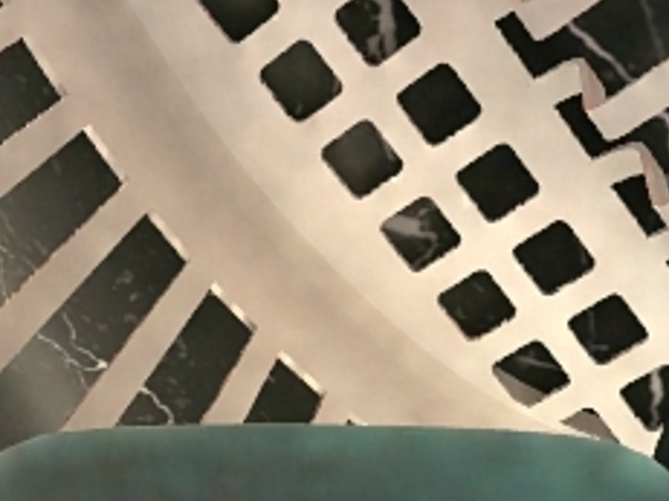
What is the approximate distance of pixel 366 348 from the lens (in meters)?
0.290

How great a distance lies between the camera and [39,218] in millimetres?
309

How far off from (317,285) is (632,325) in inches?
3.02

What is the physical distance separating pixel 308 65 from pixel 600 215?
0.074 metres

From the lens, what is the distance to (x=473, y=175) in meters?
0.284

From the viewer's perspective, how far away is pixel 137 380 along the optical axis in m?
0.231

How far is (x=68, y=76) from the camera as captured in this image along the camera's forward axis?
257 millimetres

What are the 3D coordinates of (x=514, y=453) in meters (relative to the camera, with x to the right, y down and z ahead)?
(0.015, 0.017, 0.102)

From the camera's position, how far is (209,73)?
275 mm

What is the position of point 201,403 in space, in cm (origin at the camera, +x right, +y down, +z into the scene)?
(-3.5, 4.1, 32.2)

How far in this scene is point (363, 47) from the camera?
0.277 metres

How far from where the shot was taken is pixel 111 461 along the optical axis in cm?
10.2

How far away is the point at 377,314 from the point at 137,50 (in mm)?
82

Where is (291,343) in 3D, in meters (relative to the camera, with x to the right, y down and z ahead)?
(-0.010, 0.021, 0.275)

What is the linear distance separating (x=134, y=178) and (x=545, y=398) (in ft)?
0.365

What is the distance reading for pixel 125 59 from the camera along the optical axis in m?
0.273
